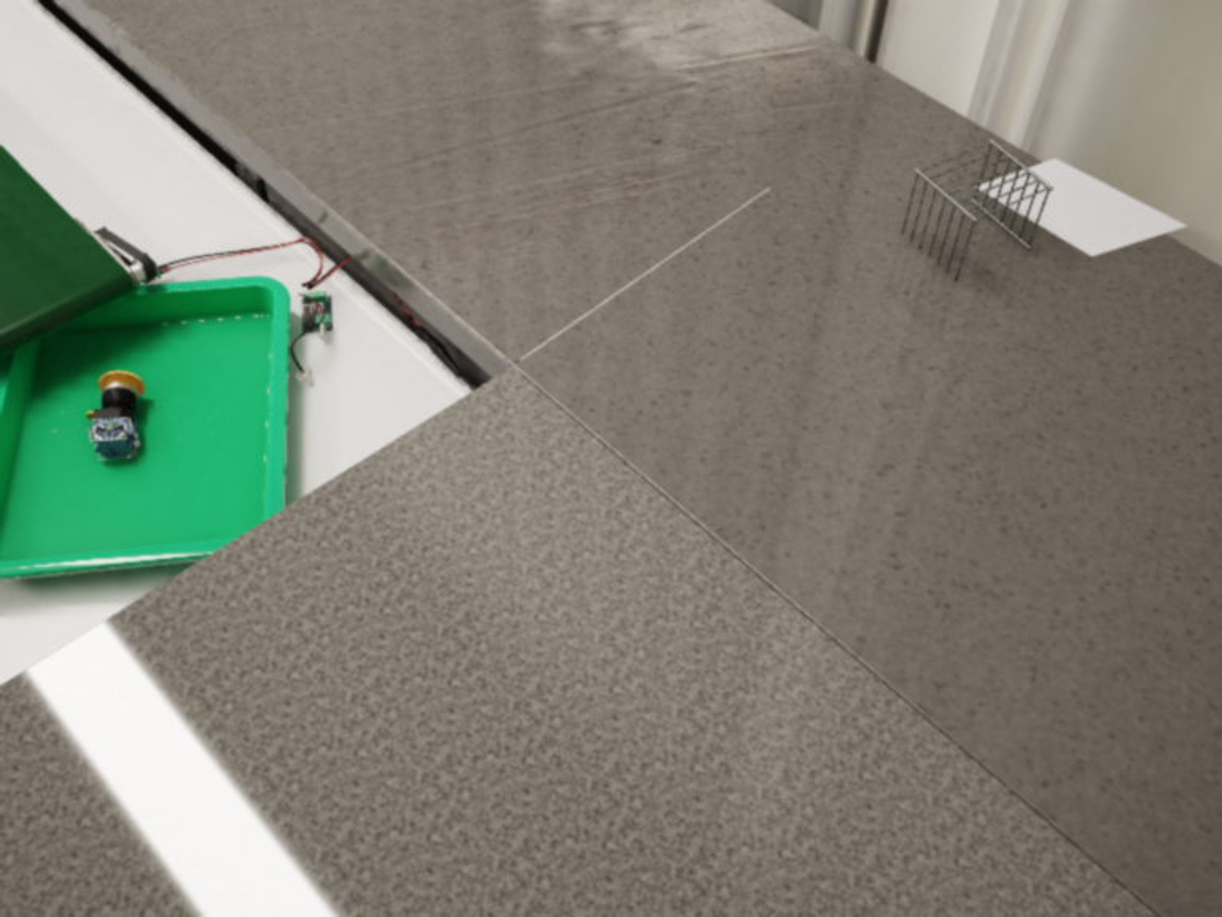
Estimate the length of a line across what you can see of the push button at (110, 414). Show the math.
True span ≈ 4.0 cm
Edges: (87, 413), (135, 417)
Span in pixels = √((135 - 87)² + (417 - 413)²) = 48 px
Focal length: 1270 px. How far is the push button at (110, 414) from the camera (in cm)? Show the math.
Depth = focal length × true span / span in pixels = 1270 × 4.0 / 48 = 105.8 cm
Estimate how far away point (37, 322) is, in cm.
109.4
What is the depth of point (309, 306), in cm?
118.4
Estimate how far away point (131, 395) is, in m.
1.09
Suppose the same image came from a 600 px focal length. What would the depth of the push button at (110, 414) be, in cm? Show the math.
Depth = focal length × true span / span in pixels = 600 × 4.0 / 48 = 50.0 cm
